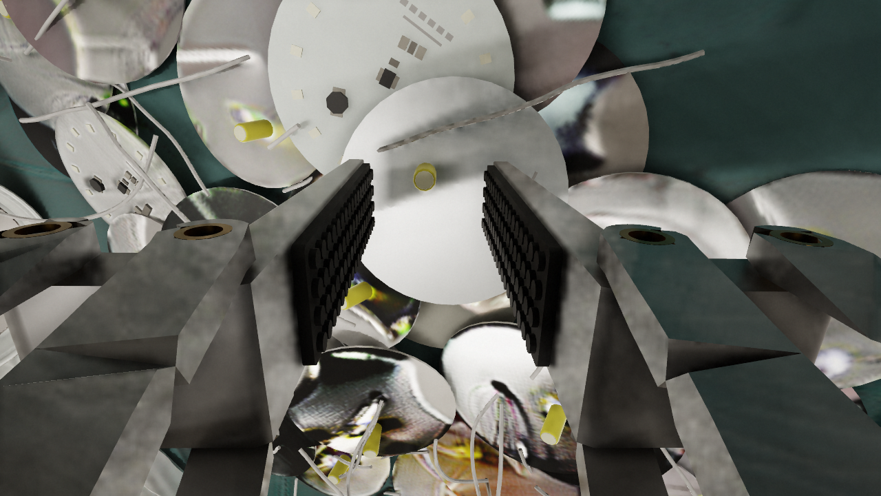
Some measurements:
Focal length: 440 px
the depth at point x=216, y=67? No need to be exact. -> 6in
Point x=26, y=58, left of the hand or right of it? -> Left
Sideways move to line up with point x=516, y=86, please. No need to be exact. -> 1in right
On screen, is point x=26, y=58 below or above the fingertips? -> Above
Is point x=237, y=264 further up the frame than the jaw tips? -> No
